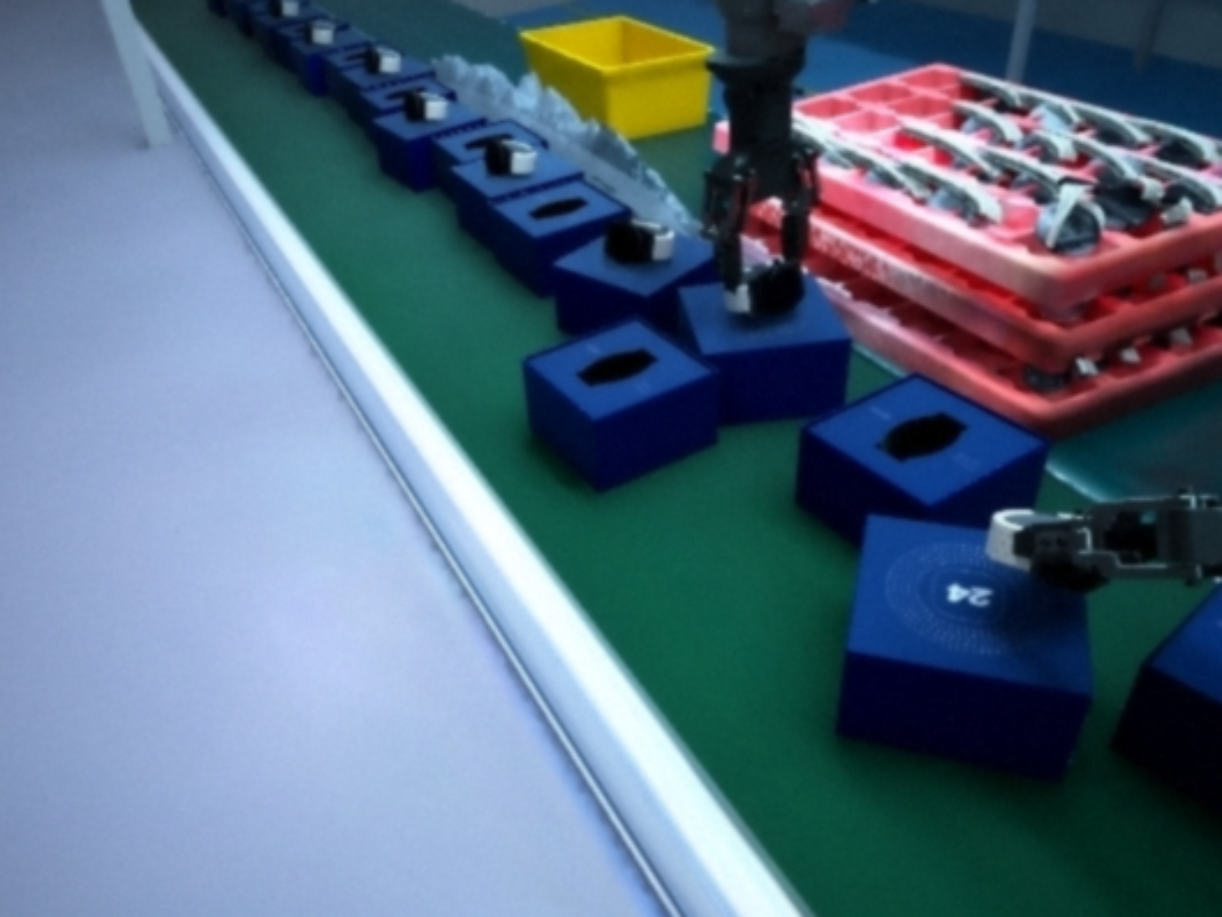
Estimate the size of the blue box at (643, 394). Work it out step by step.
Physical size ≈ 16.5 cm
Edge pixels: (537, 434), (714, 368)
Size in pixels = √((714 - 537)² + (434 - 368)²) = 189 px
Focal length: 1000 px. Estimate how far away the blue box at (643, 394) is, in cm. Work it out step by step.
Distance from the camera = focal length · physical size / size in pixels = 1000 · 16.5 / 189 = 87.3 cm
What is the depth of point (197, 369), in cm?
106.7
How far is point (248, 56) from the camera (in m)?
2.152
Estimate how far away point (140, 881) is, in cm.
58.4
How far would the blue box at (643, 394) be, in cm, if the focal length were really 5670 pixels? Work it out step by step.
Distance from the camera = focal length · physical size / size in pixels = 5670 · 16.5 / 189 = 495.0 cm
